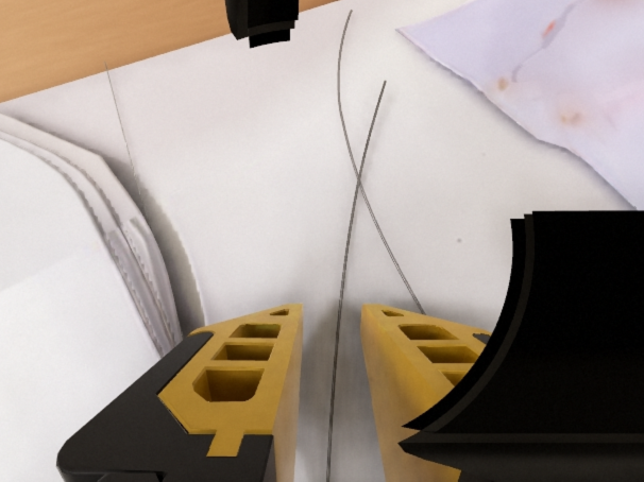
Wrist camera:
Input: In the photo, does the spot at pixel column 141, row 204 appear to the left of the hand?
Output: Yes.
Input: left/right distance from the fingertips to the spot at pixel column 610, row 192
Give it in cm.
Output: Right 12.0 centimetres.
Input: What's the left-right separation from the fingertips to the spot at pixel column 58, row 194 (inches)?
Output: Left 4.1 inches.
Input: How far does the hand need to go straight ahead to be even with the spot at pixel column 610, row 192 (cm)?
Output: About 3.9 centimetres.
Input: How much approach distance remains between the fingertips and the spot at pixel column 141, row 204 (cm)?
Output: About 4.0 centimetres.
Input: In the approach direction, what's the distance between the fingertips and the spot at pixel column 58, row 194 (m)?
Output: About 0.029 metres.
